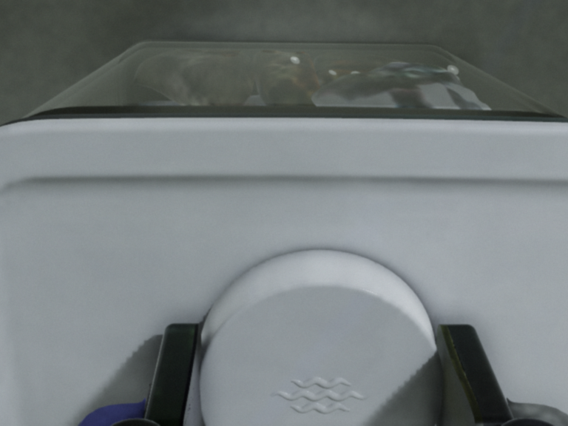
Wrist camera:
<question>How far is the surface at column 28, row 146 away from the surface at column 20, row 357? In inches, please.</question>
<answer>1.9</answer>
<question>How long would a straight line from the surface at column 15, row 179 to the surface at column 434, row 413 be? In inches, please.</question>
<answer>3.8</answer>
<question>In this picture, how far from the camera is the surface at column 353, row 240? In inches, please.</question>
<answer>6.8</answer>
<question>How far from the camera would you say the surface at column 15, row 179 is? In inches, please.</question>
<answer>6.5</answer>
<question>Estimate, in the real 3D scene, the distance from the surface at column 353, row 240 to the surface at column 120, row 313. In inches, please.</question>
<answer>2.0</answer>
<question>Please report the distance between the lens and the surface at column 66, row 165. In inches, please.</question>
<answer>6.5</answer>
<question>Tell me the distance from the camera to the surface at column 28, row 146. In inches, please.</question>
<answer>6.4</answer>
